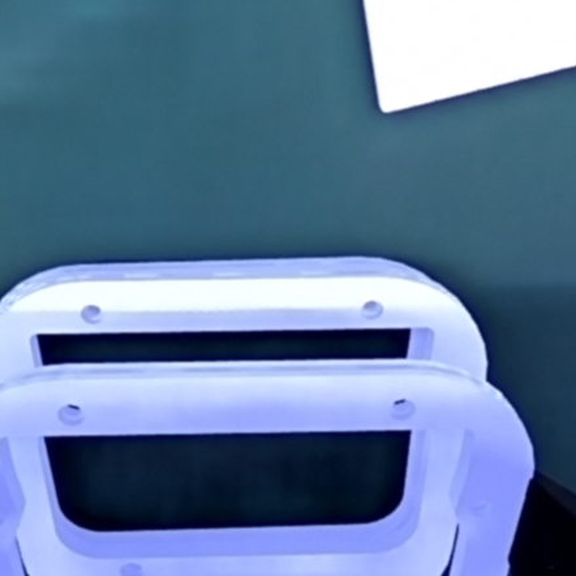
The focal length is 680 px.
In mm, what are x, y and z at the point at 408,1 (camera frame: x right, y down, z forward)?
(17, -40, 96)

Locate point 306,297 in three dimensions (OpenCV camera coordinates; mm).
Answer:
(3, 2, 111)

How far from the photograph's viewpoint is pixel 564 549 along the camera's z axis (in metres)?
0.09

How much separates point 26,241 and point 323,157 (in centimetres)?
5.1

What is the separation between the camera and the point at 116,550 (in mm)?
138

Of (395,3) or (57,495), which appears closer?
(395,3)

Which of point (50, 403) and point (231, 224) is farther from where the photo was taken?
point (231, 224)

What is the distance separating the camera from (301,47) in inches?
3.97

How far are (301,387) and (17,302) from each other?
4.9cm

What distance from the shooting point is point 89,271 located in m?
0.11

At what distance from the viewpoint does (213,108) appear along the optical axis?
0.341 feet

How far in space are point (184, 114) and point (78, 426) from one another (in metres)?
0.05

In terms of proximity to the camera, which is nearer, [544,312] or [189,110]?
[189,110]

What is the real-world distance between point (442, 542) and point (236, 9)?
0.355 ft

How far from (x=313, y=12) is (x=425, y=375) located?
0.05m

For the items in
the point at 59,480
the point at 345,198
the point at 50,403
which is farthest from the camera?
the point at 59,480

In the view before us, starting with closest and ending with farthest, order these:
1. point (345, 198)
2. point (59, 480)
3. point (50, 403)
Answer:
1. point (50, 403)
2. point (345, 198)
3. point (59, 480)

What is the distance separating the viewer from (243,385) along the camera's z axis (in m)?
0.09

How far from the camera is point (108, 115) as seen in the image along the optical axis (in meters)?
0.10

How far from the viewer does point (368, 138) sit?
108mm

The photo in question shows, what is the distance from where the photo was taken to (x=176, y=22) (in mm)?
98

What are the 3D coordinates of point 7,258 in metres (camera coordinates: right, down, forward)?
(-0.048, -0.005, 0.113)
